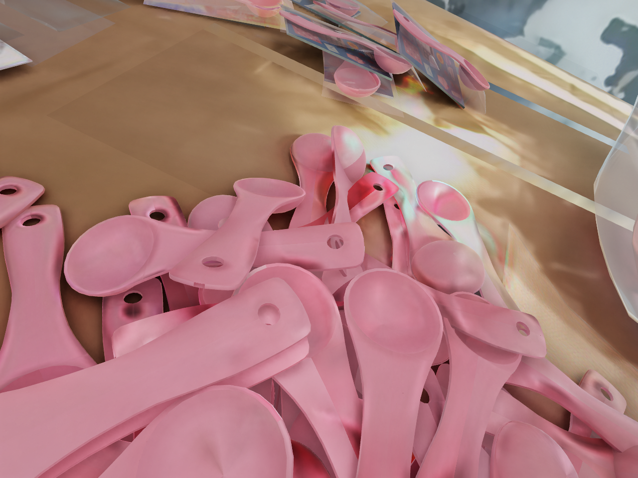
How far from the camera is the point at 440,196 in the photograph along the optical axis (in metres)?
0.241

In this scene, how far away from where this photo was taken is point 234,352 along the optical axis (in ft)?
0.327

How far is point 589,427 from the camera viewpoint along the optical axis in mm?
162

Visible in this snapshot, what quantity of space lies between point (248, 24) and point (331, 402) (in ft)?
1.076

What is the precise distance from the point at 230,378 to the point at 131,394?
24mm

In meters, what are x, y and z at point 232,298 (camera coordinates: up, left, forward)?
(-0.017, 0.025, 0.109)

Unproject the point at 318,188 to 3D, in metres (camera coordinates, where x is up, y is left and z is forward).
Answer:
(0.029, 0.000, 0.216)

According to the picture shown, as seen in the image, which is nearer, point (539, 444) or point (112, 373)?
point (112, 373)

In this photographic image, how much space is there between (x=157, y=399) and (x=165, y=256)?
64 mm

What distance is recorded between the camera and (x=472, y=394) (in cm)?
13.1

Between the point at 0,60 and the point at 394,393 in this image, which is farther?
the point at 0,60

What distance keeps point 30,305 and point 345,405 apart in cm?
11.5

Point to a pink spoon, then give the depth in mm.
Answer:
[379,329], 139 mm

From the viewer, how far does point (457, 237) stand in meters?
0.209

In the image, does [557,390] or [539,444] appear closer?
[539,444]

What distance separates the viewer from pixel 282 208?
0.186 metres

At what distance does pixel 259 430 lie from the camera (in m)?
0.095

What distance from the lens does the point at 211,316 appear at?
0.104m
